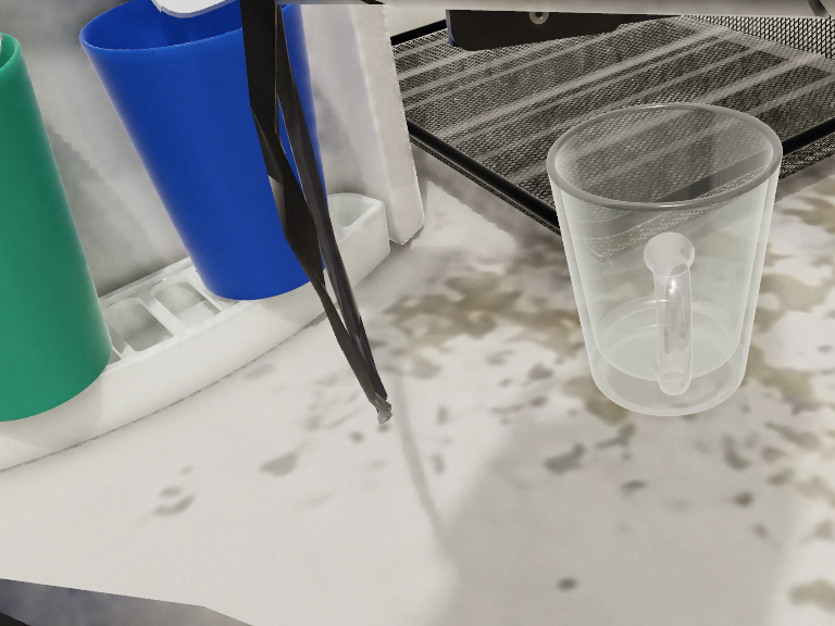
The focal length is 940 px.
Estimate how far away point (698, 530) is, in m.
0.283
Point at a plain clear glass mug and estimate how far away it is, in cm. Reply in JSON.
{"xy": [705, 210], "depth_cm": 26.8}
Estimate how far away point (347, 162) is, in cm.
43.2
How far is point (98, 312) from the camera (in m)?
0.340
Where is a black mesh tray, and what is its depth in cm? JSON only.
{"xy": [464, 166], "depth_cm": 43.1}
